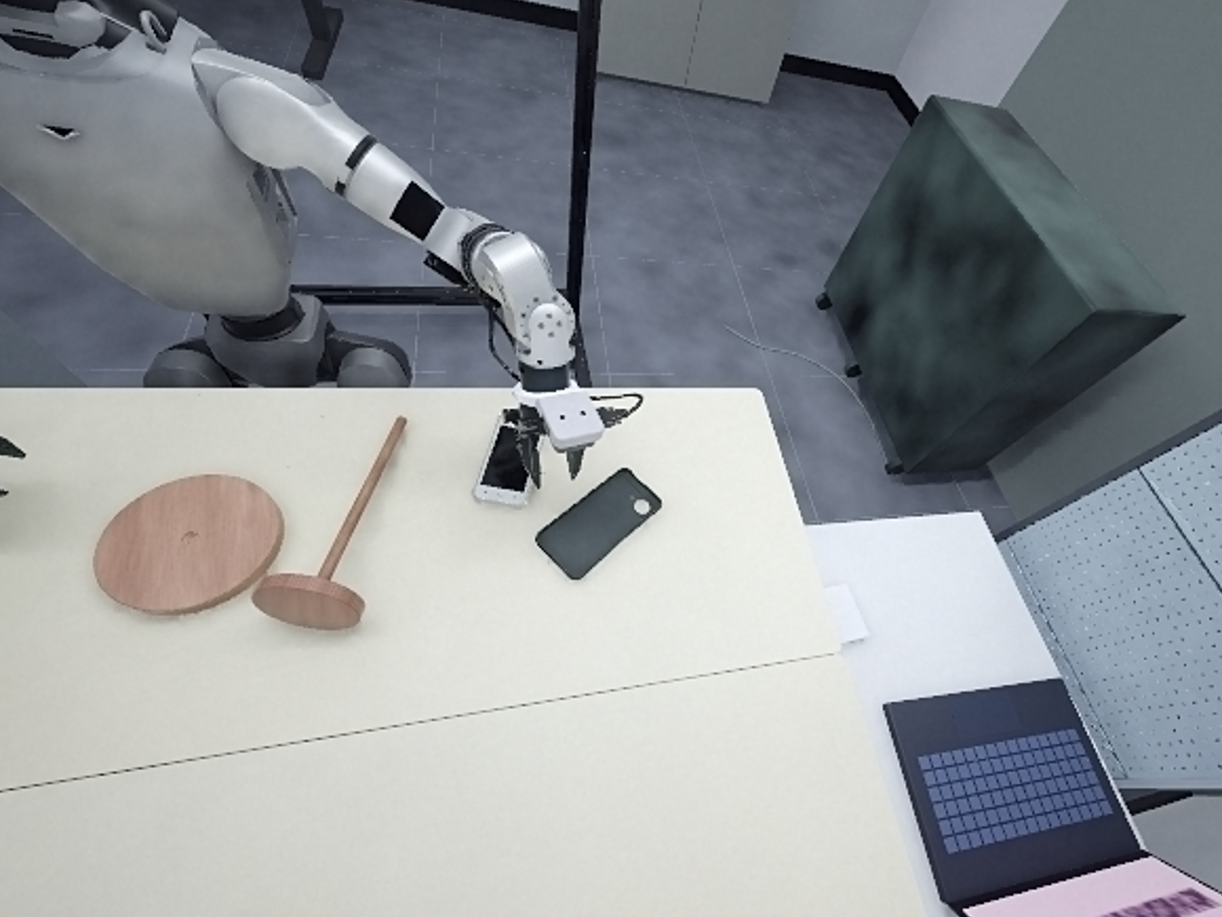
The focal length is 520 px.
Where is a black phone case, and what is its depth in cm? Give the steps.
Position in the image: (618, 517)
Edges: (552, 562), (642, 482)
Size in pixels = sqrt((642 - 552)^2 + (562 - 482)^2) = 120 px
Actual size: about 15.3 cm
Distance = focal length * actual size / size in pixels = 520 * 15.3 / 120 = 66.3 cm
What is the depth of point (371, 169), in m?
0.496
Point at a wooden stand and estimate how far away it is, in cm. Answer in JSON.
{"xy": [323, 610], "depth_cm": 47.6}
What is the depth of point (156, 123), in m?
0.435
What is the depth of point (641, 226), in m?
2.219
